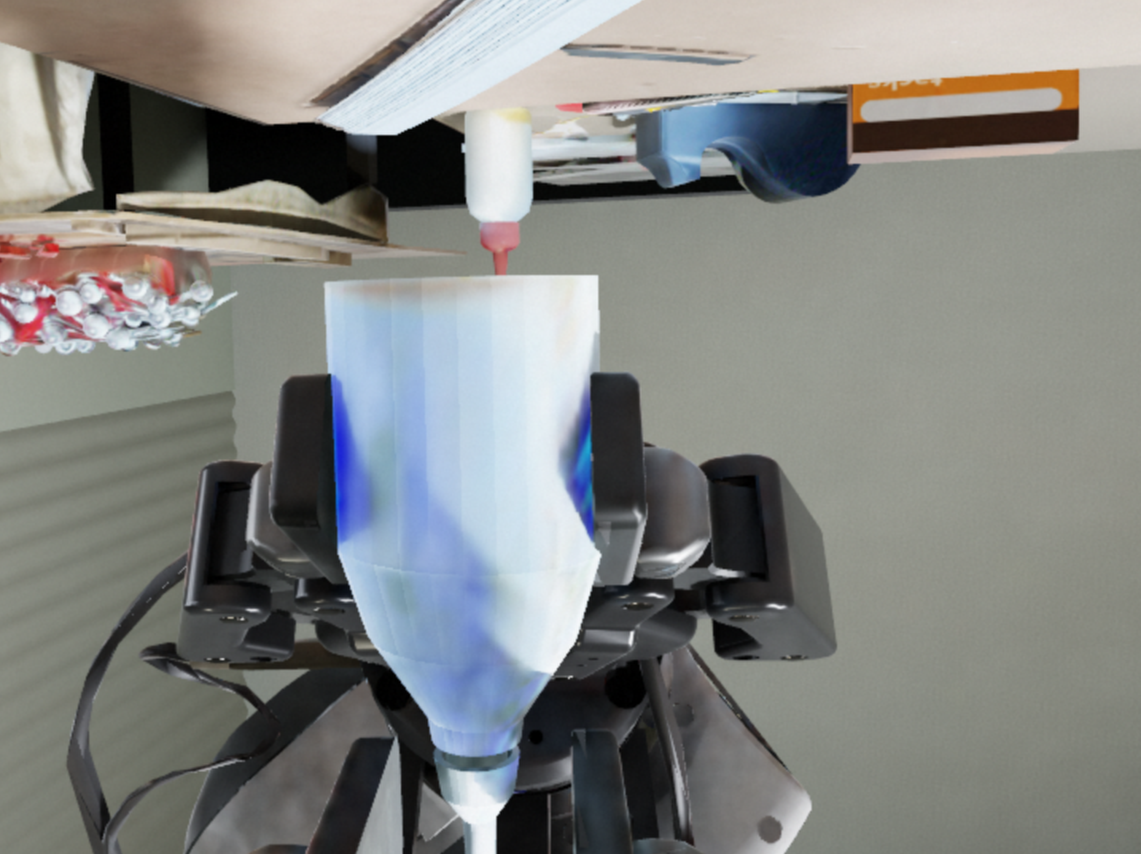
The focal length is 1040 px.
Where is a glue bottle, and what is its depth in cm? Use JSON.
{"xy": [513, 182], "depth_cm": 79.1}
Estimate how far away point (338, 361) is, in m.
0.14
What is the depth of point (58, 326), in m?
1.17
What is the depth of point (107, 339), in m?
1.15
